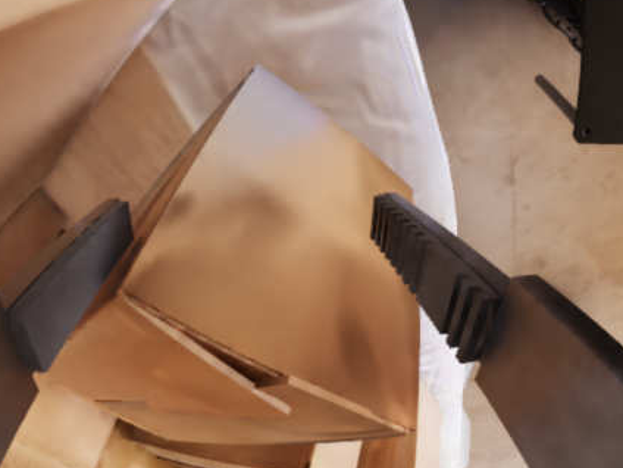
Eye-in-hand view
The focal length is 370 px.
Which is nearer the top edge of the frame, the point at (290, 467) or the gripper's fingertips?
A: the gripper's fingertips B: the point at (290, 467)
A: the gripper's fingertips
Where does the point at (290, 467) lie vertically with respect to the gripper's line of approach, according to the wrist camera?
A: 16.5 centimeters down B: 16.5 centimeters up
A: 16.5 centimeters down
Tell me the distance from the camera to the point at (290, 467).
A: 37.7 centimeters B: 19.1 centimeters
B: 19.1 centimeters
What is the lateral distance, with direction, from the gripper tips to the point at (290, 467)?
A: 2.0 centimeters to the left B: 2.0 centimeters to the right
B: 2.0 centimeters to the right
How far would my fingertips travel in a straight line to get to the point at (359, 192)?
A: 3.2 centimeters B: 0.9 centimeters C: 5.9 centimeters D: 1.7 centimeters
C: 5.9 centimeters
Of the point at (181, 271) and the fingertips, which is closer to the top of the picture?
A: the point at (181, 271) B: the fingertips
B: the fingertips
